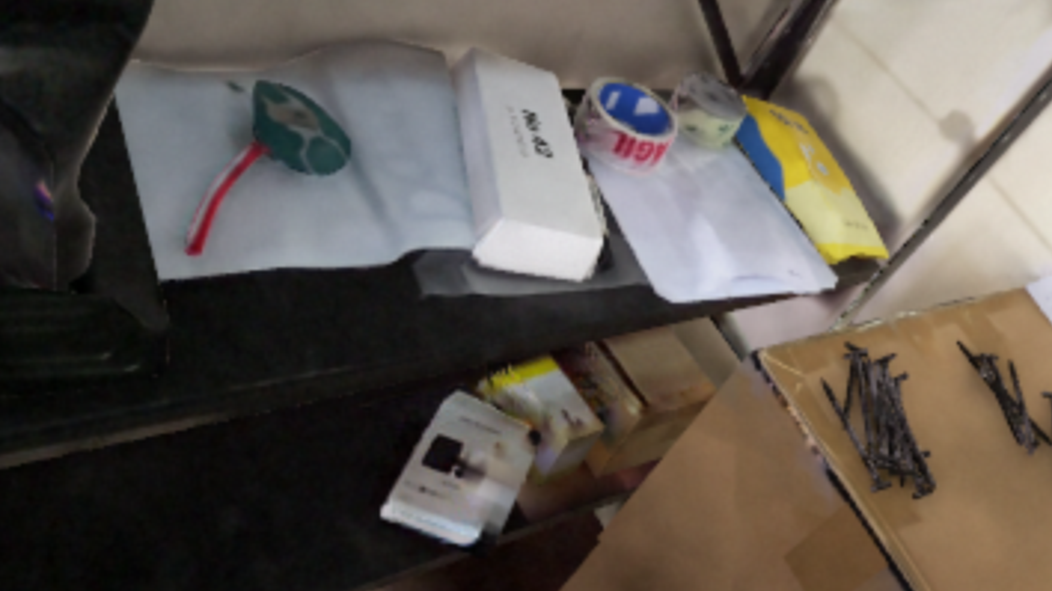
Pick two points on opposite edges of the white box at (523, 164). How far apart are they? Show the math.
True size ≈ 9.9 cm
Edges: (466, 170), (579, 160)
Apparent size = √((579 - 466)² + (170 - 160)²) = 113 px
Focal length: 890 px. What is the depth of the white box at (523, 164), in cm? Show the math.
Distance = focal length × true size / apparent size = 890 × 9.9 / 113 = 78.0 cm
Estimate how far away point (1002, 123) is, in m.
0.92
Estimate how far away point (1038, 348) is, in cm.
80.7
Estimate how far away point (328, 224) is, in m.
0.66
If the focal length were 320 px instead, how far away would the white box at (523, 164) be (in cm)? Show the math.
Distance = focal length × true size / apparent size = 320 × 9.9 / 113 = 28.0 cm
